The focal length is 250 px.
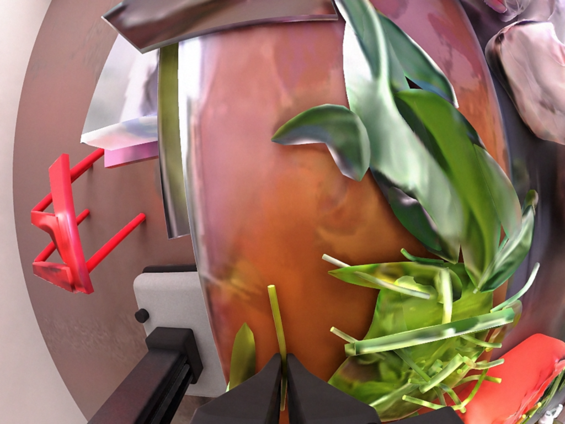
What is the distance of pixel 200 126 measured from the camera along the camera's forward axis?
0.359 feet

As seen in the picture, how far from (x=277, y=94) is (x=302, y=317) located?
109mm

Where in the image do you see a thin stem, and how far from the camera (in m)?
[281,340], 0.111 m

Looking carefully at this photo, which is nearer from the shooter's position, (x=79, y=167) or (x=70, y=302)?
(x=79, y=167)

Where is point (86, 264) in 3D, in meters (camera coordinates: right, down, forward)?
(-0.498, 0.133, 0.480)

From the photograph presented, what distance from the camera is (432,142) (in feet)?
0.31

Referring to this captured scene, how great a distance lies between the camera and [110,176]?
2.658 ft

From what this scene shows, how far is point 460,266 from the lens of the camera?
102mm

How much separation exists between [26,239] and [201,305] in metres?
1.22

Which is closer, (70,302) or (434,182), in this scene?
(434,182)

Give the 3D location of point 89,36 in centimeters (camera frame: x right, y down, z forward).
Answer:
(-100.6, -91.2, 76.6)

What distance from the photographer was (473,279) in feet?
0.30

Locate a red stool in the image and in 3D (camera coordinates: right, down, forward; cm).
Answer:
(79,280), at (-49.1, 16.6, 43.7)

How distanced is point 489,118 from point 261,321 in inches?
7.05

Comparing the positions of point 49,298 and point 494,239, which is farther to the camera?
point 49,298

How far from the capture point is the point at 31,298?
0.86 m

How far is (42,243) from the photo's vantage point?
2.731ft

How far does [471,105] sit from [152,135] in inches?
13.55

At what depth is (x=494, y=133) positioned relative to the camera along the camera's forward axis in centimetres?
10.8
